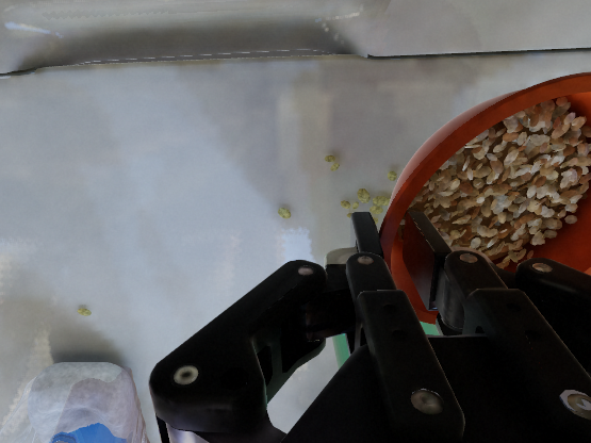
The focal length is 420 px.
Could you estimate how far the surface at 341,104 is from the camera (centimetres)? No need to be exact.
Around 21 centimeters.
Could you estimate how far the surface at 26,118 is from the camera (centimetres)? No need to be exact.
Around 20 centimeters.
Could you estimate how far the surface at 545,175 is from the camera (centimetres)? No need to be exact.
Around 18 centimeters.
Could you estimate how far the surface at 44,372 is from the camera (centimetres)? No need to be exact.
Around 28 centimeters.
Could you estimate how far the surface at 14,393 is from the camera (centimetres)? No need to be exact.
Around 32 centimeters.
